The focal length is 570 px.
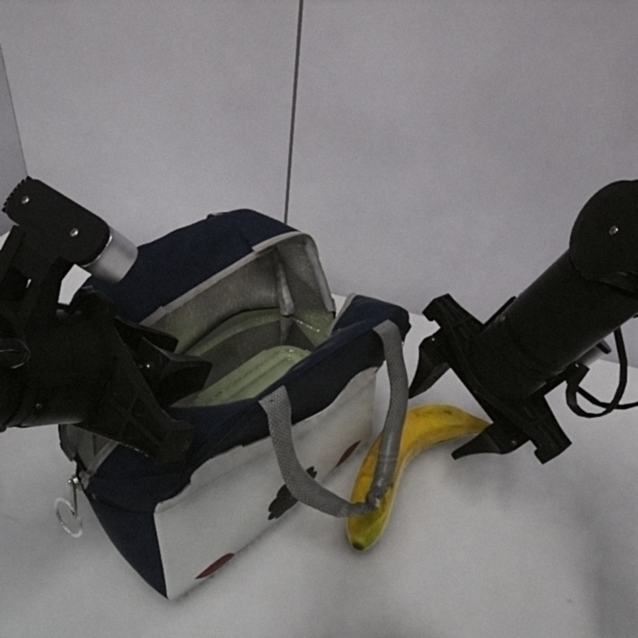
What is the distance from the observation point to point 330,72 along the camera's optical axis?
2.028 feet

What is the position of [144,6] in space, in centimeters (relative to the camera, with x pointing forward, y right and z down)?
(64.6, -19.8, -35.4)

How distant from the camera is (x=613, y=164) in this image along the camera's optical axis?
58.8 centimetres

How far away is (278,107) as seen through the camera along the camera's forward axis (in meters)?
0.656

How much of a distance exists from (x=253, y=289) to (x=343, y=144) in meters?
0.230

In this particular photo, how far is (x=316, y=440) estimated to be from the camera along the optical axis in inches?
18.22

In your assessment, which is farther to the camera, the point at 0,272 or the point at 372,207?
the point at 372,207

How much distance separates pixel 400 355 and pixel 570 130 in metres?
0.343

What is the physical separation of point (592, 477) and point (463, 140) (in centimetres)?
36.8

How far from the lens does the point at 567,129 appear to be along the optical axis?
0.582m

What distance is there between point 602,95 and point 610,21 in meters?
0.065

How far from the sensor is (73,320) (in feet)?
0.979

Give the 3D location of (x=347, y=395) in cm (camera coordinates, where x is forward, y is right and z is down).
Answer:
(46.6, 2.3, 6.3)

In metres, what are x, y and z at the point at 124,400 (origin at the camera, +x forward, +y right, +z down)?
(0.301, -0.103, 0.043)

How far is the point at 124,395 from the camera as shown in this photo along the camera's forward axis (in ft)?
0.991

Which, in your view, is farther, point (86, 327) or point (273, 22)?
point (273, 22)

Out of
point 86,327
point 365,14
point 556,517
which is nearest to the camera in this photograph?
point 86,327

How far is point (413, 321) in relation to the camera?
0.732m

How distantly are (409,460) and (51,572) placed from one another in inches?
12.29

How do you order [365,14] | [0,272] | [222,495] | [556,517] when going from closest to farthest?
1. [0,272]
2. [222,495]
3. [556,517]
4. [365,14]

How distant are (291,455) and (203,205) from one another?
0.489 meters

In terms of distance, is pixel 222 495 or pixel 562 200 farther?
pixel 562 200

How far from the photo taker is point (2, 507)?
1.541ft
